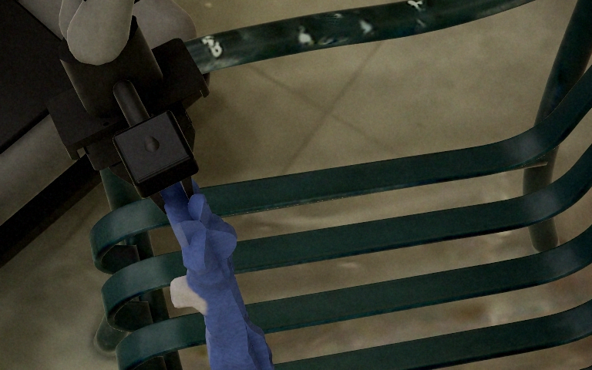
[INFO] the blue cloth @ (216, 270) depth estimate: 1.55 metres
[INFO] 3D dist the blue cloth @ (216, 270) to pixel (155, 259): 0.52 metres
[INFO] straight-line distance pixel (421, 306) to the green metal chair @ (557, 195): 0.18 metres
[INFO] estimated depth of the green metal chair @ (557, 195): 2.12 metres
